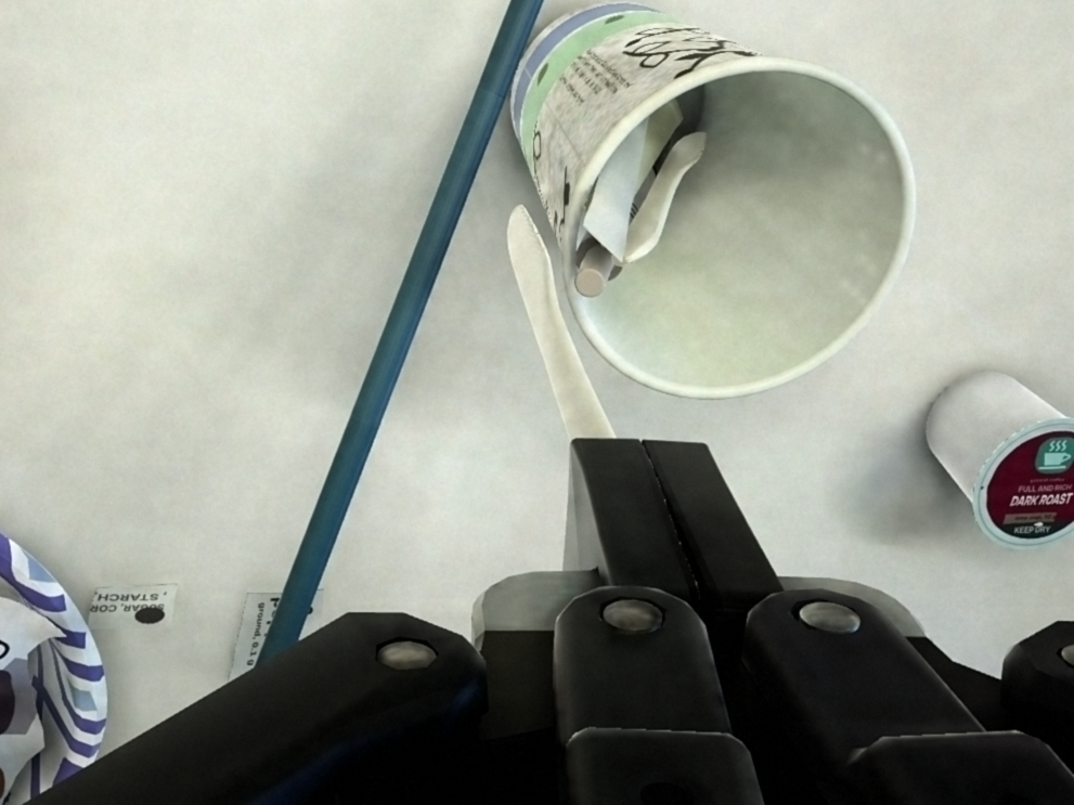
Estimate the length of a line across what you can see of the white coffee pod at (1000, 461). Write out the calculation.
Real span ≈ 6.0 cm
Edges: (1000, 373), (1000, 544)
Span in pixels = 544 − 373 = 171 px
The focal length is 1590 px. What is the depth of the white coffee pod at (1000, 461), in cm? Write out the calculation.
Distance = focal length × real span / span in pixels = 1590 × 6.0 / 171 = 55.8 cm
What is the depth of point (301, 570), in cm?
40.4
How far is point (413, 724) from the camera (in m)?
0.11
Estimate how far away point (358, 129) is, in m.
0.48
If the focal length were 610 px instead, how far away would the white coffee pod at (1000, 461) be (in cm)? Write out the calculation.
Distance = focal length × real span / span in pixels = 610 × 6.0 / 171 = 21.4 cm
